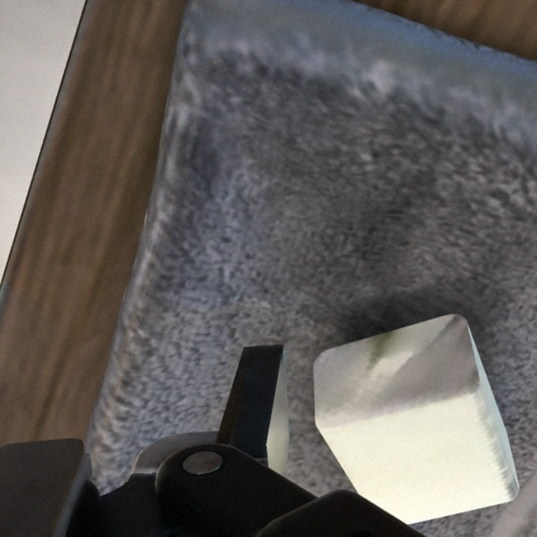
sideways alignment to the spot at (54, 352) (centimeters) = left by 11.3
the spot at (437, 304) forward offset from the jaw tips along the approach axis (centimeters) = 4.7
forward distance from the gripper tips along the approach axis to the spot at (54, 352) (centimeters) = 7.1
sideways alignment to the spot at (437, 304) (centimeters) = left by 0.9
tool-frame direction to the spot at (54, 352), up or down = down
